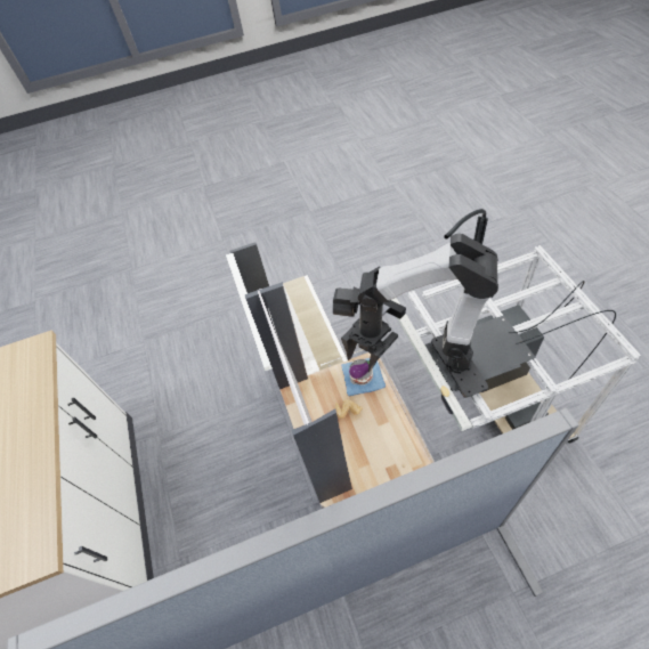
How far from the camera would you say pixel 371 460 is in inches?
48.58

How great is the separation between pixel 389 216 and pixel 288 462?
4.666 feet

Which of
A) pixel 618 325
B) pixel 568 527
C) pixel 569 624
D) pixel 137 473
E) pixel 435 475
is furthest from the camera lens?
pixel 618 325

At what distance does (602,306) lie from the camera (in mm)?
2138

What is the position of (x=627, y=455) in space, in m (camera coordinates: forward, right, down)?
(1.753, 1.100, 0.475)

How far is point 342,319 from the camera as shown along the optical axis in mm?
2247

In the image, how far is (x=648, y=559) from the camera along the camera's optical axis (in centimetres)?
155.6

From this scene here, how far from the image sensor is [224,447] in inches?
76.49

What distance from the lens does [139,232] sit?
108.46 inches

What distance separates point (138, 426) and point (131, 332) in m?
0.506

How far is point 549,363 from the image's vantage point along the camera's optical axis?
200.3 cm

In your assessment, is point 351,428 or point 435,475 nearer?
point 435,475

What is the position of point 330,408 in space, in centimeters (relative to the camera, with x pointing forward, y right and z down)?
(133.0, 1.6, 23.0)

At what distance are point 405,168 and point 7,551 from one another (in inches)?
99.42

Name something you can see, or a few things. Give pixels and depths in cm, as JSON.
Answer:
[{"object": "blue cloth", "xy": [376, 380], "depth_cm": 135.6}]

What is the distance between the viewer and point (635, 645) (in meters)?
1.433

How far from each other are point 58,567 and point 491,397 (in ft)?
4.800

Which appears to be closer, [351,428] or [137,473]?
[351,428]
